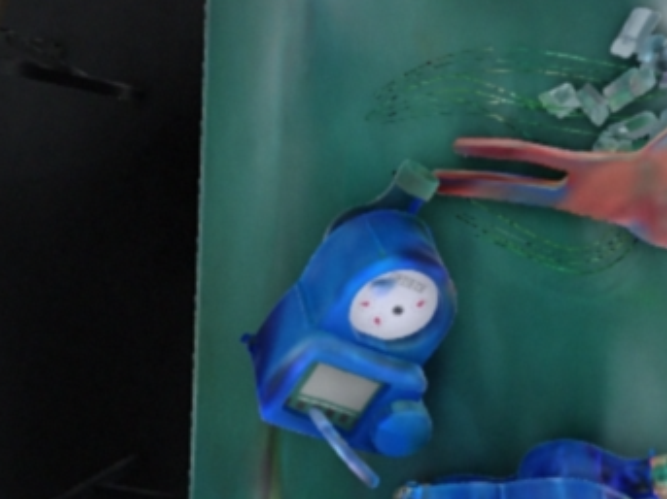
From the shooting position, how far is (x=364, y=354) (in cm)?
52.3

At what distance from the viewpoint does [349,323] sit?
1.698 feet

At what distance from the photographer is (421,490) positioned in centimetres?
54.6

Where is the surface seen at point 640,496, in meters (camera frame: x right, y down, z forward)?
(0.197, 0.158, 0.523)

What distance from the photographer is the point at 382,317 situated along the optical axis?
1.753 feet

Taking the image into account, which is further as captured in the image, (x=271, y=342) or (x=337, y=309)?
(x=271, y=342)

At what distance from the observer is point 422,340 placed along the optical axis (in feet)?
1.760

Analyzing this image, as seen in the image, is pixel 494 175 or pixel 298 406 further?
pixel 494 175

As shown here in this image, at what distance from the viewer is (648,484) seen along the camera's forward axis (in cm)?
51.9

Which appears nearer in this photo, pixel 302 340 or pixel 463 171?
pixel 302 340

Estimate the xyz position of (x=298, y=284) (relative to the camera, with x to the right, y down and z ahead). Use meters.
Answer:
(-0.024, 0.024, 0.553)

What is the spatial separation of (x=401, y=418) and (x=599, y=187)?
7.95 inches

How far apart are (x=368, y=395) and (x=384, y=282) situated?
78 mm

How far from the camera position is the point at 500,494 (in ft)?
1.712

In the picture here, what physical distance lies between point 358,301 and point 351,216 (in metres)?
0.070

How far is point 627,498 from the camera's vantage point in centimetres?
51.1
